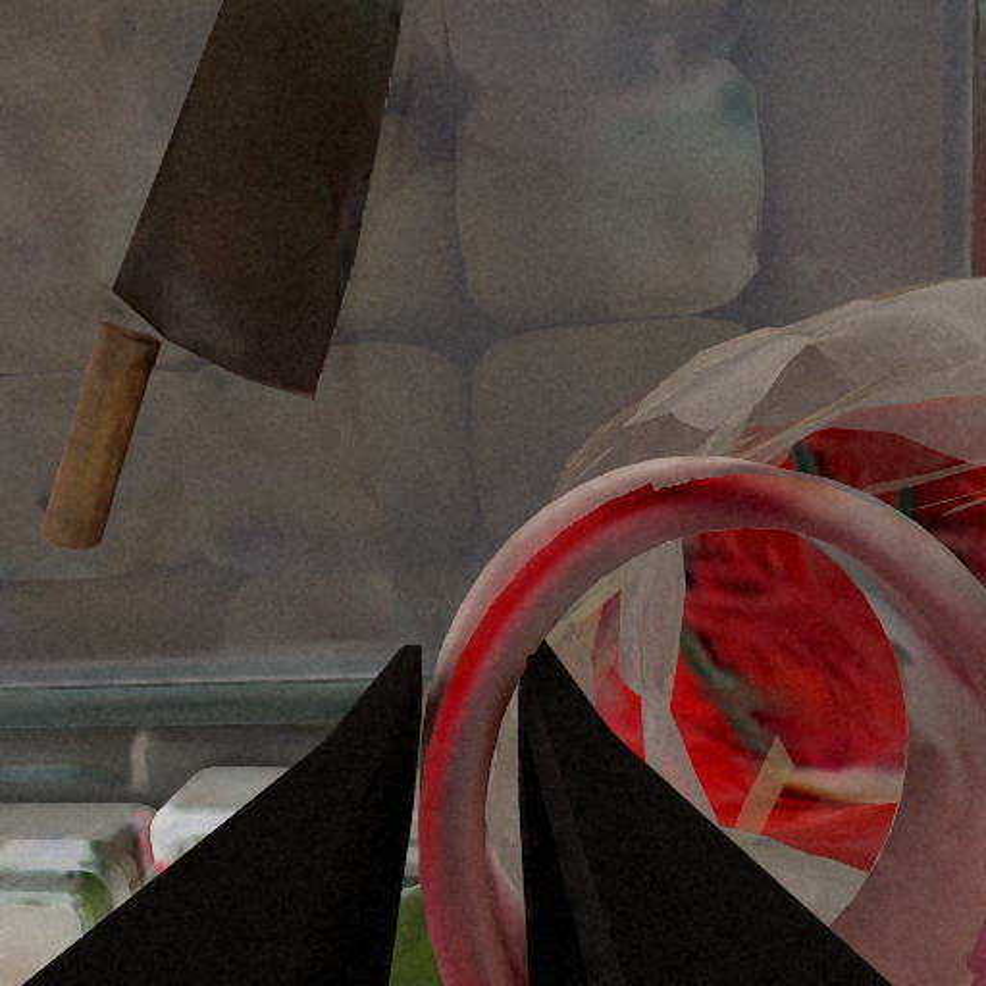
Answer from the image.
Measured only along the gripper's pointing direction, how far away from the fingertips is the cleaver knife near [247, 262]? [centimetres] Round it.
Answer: Around 26 cm forward.
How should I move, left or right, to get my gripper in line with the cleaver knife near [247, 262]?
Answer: That's left.
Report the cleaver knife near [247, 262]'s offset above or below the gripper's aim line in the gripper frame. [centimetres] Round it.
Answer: The gripper should go 2 cm up.
